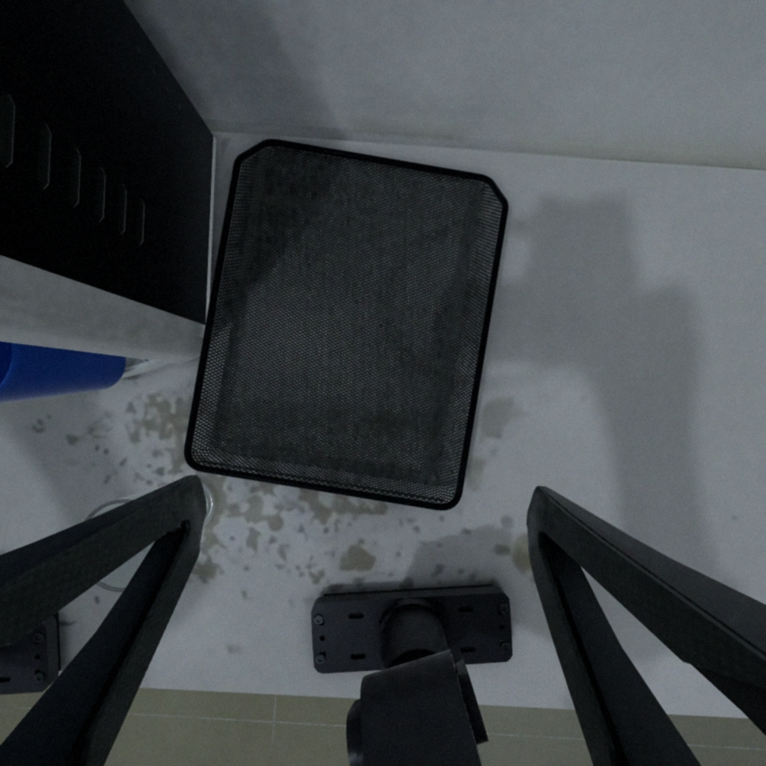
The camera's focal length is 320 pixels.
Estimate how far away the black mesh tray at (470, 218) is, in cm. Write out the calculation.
Real size ≈ 35.4 cm
Opposite edges: (319, 491), (375, 155)
Size in the image = sqrt((375 - 319)^2 + (491 - 155)^2) = 341 px
Depth = focal length * real size / size in the image = 320 * 35.4 / 341 = 33.2 cm
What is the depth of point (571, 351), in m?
0.34
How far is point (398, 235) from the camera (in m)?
0.34
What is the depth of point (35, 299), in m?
0.17
